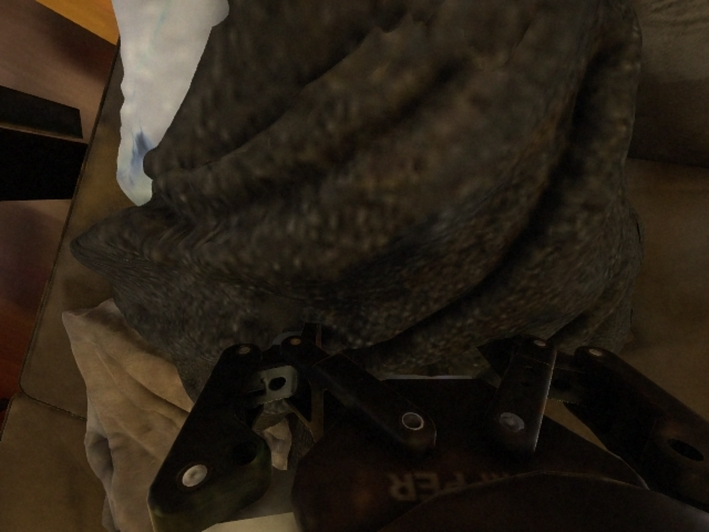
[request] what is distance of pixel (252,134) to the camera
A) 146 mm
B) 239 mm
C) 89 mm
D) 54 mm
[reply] C
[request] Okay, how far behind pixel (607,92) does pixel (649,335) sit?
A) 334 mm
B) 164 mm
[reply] B
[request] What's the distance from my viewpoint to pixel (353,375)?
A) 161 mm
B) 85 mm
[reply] B
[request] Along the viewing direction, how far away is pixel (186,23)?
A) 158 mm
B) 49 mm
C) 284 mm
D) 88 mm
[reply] D
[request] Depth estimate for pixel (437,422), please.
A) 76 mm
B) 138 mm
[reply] A
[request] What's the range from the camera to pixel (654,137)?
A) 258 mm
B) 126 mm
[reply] A
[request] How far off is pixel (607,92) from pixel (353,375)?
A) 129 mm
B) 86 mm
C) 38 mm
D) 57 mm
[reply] A
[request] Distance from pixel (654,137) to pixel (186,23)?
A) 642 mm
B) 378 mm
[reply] B
